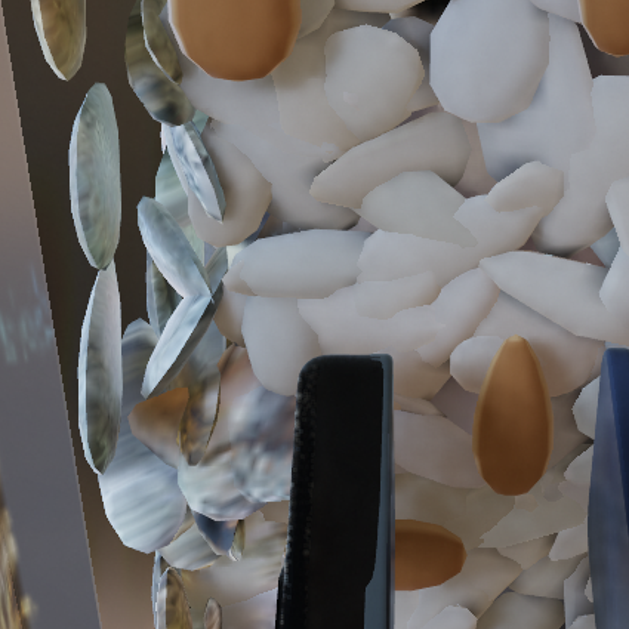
Tell me if the brown seed at (514, 369) is nearer to the camera than 7 cm. Return a boolean. Answer: False
Range to the spot at pixel (320, 203)? Tell me briefly. Answer: Its depth is about 13.8 cm.
I'd like the distance from the camera to the spot at pixel (139, 18). Tell me briefly. Answer: I'd say 13.3 cm.
What depth does the camera see the spot at pixel (613, 17) at? Tell me briefly. Answer: Somewhere near 12.1 cm.
From the camera, how far is the spot at pixel (570, 320)? Tell me briefly. Answer: 14.3 cm.
Compare the depth of the spot at pixel (357, 580) and the spot at pixel (561, 264). Which is farther? Tell me briefly. Answer: I'd go with the spot at pixel (561, 264).
What's the depth of the spot at pixel (549, 65) in this frame? Tell me briefly. Answer: I'd say 12.8 cm.
